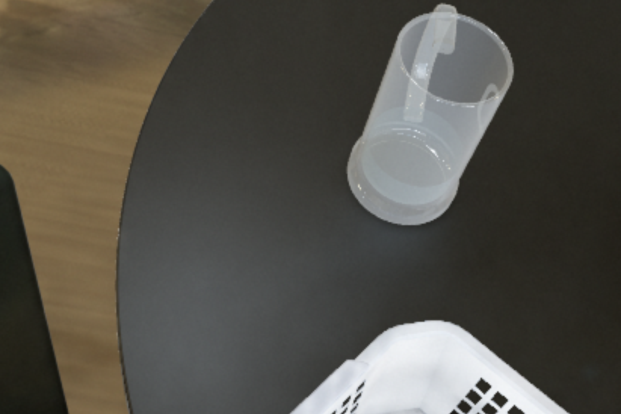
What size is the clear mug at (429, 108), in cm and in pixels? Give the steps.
Actual span: about 16.6 cm
Edge pixels: (377, 215), (474, 19)
Apparent span = sqrt((474 - 377)^2 + (215 - 19)^2) = 219 px
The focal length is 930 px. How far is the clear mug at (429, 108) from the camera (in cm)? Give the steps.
Distance = focal length * actual span / apparent span = 930 * 16.6 / 219 = 70.5 cm
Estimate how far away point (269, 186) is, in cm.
75.4
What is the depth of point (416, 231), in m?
0.76
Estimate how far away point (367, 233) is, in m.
0.75
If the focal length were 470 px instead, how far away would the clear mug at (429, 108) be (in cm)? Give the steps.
Distance = focal length * actual span / apparent span = 470 * 16.6 / 219 = 35.6 cm
